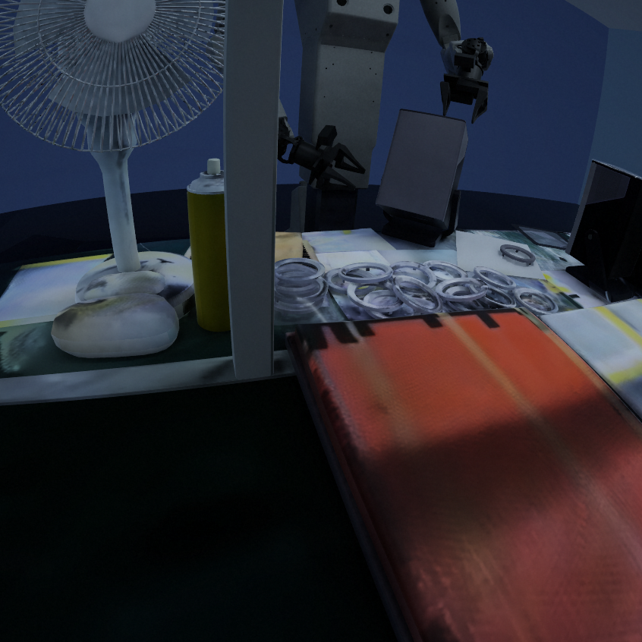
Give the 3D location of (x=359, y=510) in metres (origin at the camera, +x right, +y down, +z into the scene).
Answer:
(0.031, 0.148, 0.283)

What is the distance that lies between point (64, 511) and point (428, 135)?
2.735ft

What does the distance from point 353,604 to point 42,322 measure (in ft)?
1.74

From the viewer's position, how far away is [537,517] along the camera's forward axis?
0.26m

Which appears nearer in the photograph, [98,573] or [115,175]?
[98,573]

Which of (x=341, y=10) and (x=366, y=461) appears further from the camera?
(x=341, y=10)

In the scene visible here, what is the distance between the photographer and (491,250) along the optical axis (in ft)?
2.69

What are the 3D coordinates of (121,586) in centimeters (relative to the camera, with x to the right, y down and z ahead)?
(-14.5, 19.9, 21.8)

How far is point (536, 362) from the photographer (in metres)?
0.43

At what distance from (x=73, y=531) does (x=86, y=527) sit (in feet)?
0.04

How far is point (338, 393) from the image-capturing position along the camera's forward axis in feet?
1.16

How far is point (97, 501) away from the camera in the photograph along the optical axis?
27.5cm

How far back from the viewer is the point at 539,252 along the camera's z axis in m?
0.87

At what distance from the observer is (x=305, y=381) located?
0.40 metres

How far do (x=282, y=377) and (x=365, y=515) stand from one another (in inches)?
7.94

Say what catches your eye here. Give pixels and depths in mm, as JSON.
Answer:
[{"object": "white desk fan", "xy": [114, 39], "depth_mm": 246}, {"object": "orange-red rectangular slab", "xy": [559, 512], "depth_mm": 258}]

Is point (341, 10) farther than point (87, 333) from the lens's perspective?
Yes

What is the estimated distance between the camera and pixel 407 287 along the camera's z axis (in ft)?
2.00
